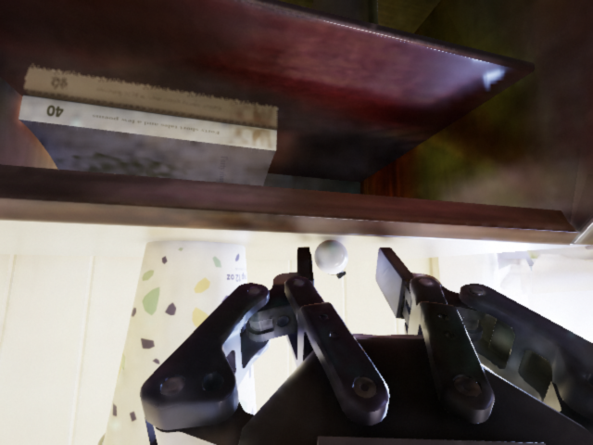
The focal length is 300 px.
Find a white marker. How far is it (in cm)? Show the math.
Position in the image: (330, 254)
Opposite edges: (314, 257), (348, 257)
Span in the image = 348 - 314 = 34 px
True span ≈ 1.6 cm
Depth = focal length * true span / span in the image = 300 * 1.6 / 34 = 14.1 cm
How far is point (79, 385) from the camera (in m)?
0.342
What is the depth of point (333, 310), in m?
0.100
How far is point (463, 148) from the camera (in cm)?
25.5
